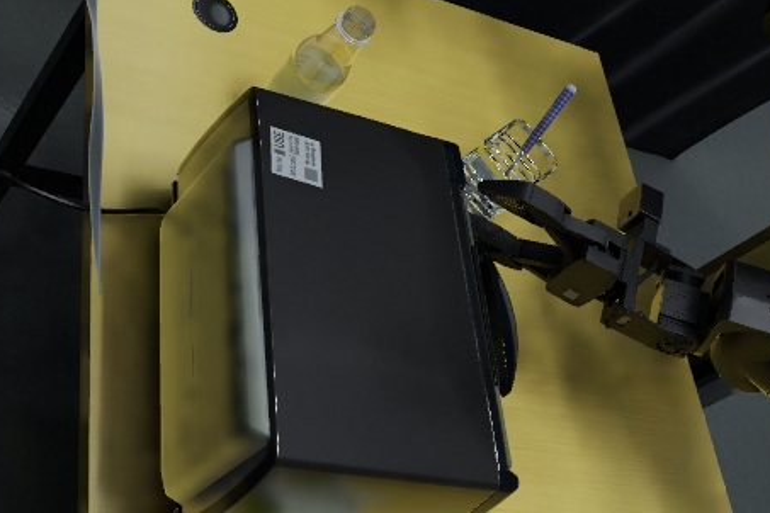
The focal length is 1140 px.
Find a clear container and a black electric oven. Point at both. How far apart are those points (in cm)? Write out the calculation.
Clear container: at (305, 75), depth ≈ 118.7 cm
Black electric oven: at (328, 401), depth ≈ 87.8 cm
Difference in the image plane ≈ 27.9 cm
Depth difference = 118.7 − 87.8 = 30.9 cm
Distance = √(difference in the image plane² + depth difference²) = √(27.9² + 30.9²) = 41.6 cm
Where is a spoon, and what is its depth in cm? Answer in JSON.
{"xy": [566, 92], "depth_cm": 134.1}
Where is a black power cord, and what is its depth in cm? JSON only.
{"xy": [2, 172], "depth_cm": 104.5}
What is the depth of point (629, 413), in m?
1.346
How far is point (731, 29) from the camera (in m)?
2.479
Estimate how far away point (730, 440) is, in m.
2.511
